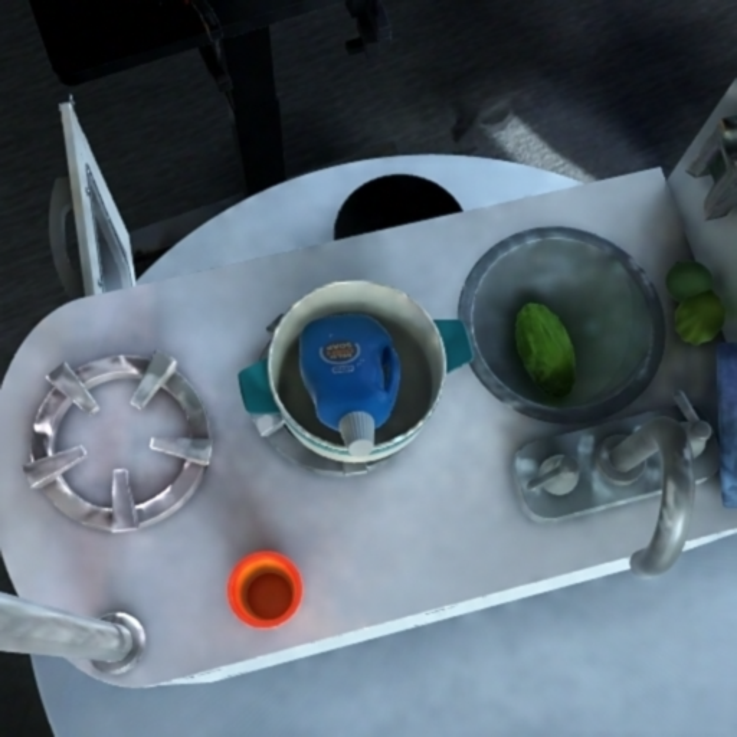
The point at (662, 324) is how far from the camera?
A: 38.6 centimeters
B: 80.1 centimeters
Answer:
B: 80.1 centimeters
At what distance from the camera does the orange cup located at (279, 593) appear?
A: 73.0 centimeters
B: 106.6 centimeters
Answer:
A: 73.0 centimeters
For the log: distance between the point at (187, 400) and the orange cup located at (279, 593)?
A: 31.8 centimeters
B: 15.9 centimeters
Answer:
B: 15.9 centimeters
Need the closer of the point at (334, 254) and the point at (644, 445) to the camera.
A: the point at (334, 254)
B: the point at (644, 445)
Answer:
B: the point at (644, 445)
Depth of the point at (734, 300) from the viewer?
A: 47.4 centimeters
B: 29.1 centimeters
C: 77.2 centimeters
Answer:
C: 77.2 centimeters
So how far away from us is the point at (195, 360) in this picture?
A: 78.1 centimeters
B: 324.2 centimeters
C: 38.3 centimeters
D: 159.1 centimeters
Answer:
A: 78.1 centimeters
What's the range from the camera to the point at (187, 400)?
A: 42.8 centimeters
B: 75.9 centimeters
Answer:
B: 75.9 centimeters
